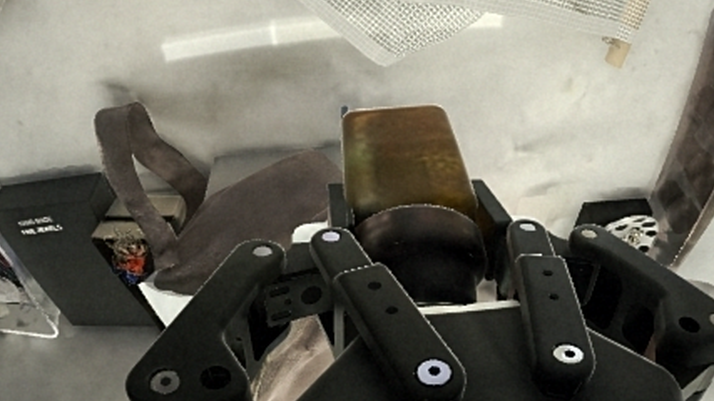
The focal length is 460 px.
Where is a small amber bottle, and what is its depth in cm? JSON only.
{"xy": [385, 154], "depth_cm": 15.7}
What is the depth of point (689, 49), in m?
0.261
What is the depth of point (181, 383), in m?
0.075
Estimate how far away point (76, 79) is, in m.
0.265
